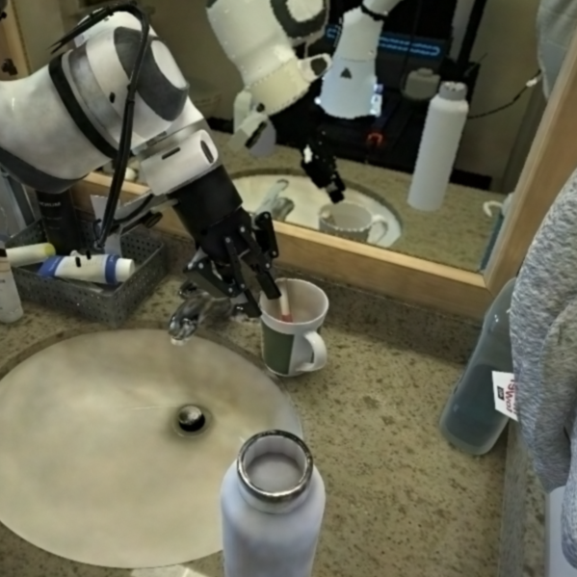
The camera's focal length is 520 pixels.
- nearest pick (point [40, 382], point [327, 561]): Point [327, 561]
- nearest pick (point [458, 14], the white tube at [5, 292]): Point [458, 14]
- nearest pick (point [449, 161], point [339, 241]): Point [449, 161]
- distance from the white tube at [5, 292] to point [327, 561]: 55.7 centimeters
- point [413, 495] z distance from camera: 59.3 centimeters
